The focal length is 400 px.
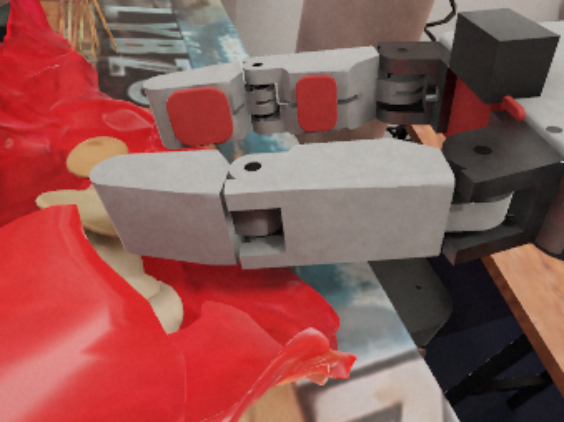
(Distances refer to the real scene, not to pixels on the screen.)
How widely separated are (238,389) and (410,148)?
3.64 inches

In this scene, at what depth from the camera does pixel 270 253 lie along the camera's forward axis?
0.143 metres

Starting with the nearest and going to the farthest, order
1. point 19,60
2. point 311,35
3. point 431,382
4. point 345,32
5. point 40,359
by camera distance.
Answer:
point 40,359
point 431,382
point 19,60
point 345,32
point 311,35

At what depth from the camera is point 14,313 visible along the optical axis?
0.075m

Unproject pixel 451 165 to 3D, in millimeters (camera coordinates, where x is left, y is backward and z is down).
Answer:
(-56, -126, -15)

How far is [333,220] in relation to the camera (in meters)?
0.131

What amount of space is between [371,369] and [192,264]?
0.103 m

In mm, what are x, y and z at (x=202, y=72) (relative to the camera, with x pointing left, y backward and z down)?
(41, -210, -73)

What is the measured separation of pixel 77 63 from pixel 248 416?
0.281 m

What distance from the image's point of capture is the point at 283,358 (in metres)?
0.093

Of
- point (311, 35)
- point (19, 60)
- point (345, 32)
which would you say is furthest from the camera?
point (311, 35)

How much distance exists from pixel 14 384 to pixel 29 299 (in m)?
0.015

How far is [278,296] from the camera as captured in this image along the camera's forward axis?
0.663 feet

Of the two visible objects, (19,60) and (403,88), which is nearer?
(403,88)

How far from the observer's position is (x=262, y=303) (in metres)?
0.199

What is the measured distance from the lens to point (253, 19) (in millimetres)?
1067

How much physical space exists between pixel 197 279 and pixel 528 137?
15.8 centimetres

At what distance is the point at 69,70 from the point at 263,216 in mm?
248

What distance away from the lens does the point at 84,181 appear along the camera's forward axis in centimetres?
24.0

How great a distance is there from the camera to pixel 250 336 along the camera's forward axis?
0.449 feet

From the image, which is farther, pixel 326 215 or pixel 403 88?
pixel 403 88

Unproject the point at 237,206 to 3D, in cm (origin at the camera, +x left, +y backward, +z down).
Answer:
(1.4, -12.9, -0.1)

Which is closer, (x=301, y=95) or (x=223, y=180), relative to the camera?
(x=223, y=180)
